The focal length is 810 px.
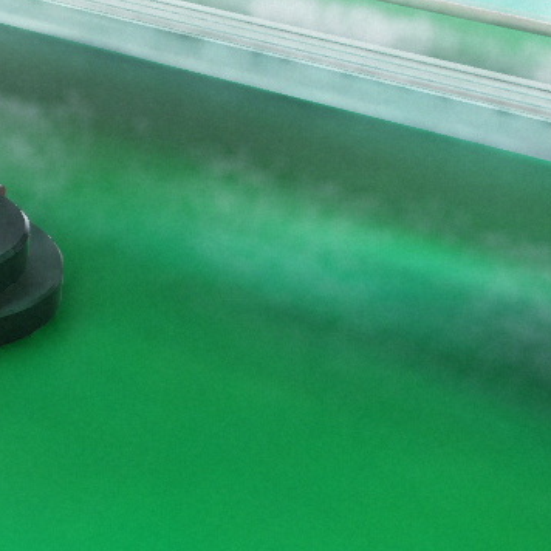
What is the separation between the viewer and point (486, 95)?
295 mm

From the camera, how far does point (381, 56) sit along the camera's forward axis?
0.323m

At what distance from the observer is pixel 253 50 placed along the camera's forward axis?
29.7 cm

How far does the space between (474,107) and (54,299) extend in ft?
0.624

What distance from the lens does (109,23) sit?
1.016 feet

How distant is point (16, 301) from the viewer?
0.418 ft

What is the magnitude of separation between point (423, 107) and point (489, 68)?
0.481 ft

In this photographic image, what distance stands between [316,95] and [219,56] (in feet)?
0.131

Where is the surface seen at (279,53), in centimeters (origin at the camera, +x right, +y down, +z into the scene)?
(0.1, -8.2, 29.6)

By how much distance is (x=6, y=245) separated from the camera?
13.0 cm

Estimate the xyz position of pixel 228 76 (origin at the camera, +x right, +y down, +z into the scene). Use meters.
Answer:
(-0.018, -0.075, 0.303)

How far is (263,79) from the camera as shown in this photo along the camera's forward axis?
11.79 inches

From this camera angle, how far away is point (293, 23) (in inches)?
17.14

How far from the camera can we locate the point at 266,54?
0.296 meters

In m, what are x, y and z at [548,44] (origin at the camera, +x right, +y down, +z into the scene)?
(0.173, -0.148, 0.524)
